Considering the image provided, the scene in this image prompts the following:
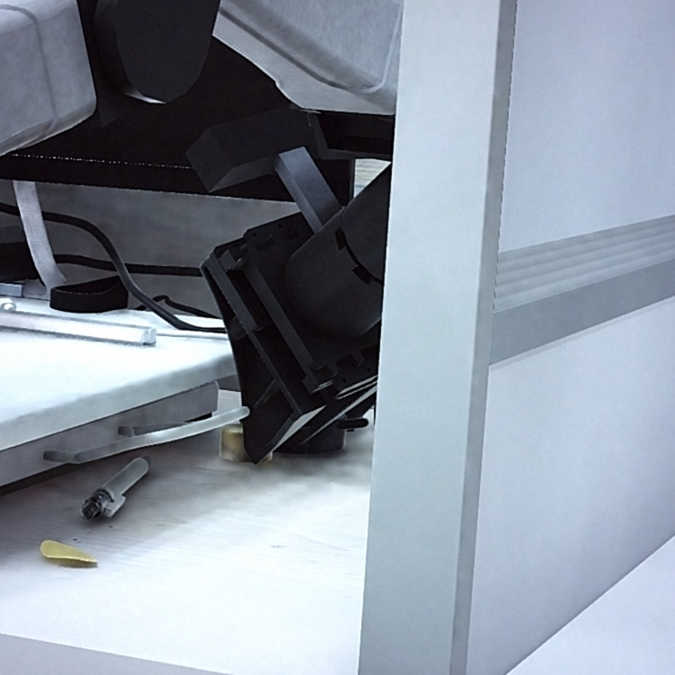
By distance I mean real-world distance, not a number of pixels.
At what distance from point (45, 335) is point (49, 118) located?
1.463ft

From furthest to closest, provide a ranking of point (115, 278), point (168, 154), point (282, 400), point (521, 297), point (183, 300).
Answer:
point (183, 300)
point (115, 278)
point (168, 154)
point (282, 400)
point (521, 297)

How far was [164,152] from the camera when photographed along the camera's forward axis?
125.2cm

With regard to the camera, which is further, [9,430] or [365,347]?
[365,347]

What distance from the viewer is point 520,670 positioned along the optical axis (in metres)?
0.809

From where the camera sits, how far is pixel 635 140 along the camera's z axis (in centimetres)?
96.4

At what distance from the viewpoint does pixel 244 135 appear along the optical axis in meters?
1.128

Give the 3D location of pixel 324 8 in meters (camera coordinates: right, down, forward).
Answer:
(-0.006, -0.146, 0.958)

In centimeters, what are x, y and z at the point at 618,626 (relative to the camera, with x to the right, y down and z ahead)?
(11.5, 11.9, 88.3)

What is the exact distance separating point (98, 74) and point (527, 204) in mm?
169

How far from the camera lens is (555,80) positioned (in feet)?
2.734

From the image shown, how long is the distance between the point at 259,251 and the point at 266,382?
77mm

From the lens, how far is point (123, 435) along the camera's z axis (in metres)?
1.185

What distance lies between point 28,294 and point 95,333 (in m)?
0.180

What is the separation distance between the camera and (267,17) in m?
0.923

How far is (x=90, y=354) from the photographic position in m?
1.172

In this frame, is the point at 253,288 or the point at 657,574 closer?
the point at 657,574
